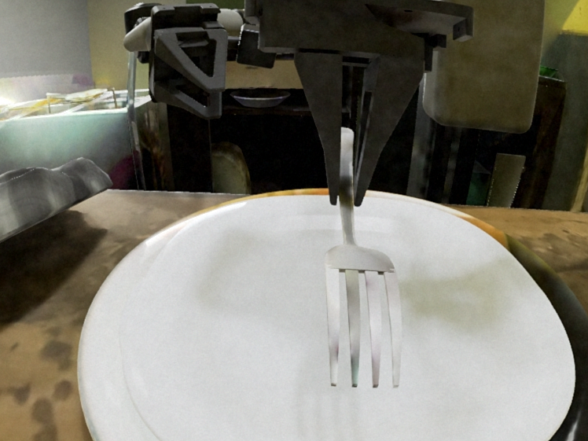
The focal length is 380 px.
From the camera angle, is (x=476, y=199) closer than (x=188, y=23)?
No

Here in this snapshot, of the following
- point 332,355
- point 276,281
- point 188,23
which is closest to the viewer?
point 332,355

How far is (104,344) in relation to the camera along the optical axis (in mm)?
147

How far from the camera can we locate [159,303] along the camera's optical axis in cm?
16.6

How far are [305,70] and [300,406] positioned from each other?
134 millimetres

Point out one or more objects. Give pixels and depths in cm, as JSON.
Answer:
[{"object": "steel fork", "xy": [354, 253], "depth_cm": 13.7}]

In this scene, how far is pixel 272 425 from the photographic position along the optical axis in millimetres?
121

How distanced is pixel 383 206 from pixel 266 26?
0.514 ft

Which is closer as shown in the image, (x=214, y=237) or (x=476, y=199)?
(x=214, y=237)

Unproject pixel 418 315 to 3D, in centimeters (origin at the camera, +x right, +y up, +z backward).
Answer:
(6.2, -4.7, -18.0)

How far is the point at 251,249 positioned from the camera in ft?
0.750

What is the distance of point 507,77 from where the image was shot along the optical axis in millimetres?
462

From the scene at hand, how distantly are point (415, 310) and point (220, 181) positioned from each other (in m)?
1.460

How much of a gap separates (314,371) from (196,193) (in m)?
0.245

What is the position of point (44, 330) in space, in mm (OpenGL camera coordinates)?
(-143, -65, -182)

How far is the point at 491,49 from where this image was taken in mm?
446

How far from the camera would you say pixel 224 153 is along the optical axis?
1.591 meters

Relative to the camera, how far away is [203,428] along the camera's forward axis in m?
0.111
